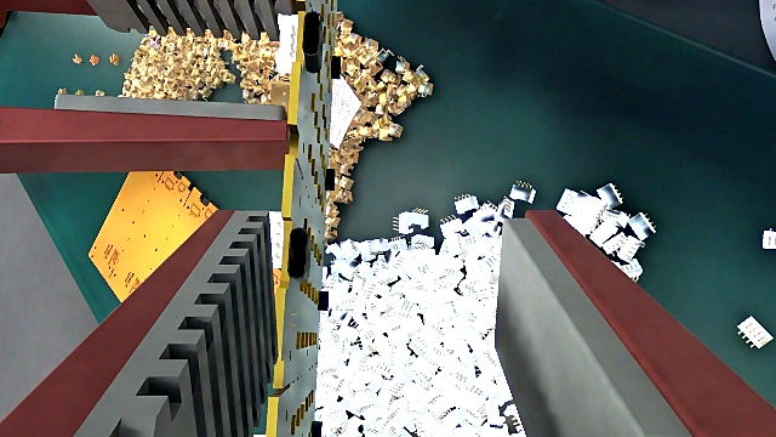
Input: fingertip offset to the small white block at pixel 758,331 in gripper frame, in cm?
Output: Right by 14.1 centimetres, down by 8.0 centimetres and forward by 12.3 centimetres
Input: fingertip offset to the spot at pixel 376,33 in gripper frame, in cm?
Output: Left by 0.1 centimetres, up by 2.2 centimetres and forward by 30.6 centimetres
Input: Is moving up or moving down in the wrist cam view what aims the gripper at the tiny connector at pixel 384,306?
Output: Down
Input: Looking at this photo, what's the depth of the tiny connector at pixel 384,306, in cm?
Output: Approximately 30.5 centimetres
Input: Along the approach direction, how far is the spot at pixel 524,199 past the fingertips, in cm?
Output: Approximately 19.6 centimetres
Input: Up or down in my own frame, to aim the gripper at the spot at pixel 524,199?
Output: Down
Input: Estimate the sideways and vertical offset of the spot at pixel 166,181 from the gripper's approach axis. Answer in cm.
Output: Left by 16.0 centimetres and down by 8.6 centimetres
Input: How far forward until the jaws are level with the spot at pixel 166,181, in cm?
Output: Approximately 36.1 centimetres
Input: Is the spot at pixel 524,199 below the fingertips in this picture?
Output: No
